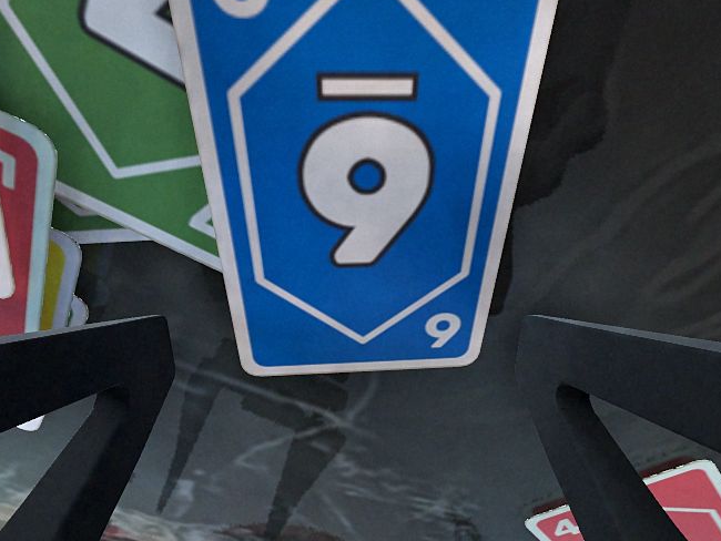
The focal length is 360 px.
Question: depth from camera for the surface at (311,192)
Report lengths in centimeters. Format: JSON
Answer: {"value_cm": 6.3}

Question: I need the actual distance from the surface at (409,139) to the surface at (4,296), not the on-screen one. Report lengths in centimeters. Format: JSON
Answer: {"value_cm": 8.4}

Question: Distance of the surface at (445,7) from the lens (centimeters)? Format: JSON
Answer: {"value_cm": 5.1}

Question: dist the surface at (276,213) to the surface at (681,366) (centimeters)? Format: JSON
Answer: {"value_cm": 6.0}

Question: Quick sanity check: the surface at (409,139) more than 12 cm out from the camera? Format: JSON
Answer: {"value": false}

Question: I'm wondering how far the surface at (445,7) is from the surface at (311,192). Report lengths in centimeters. Format: JSON
Answer: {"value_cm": 3.5}

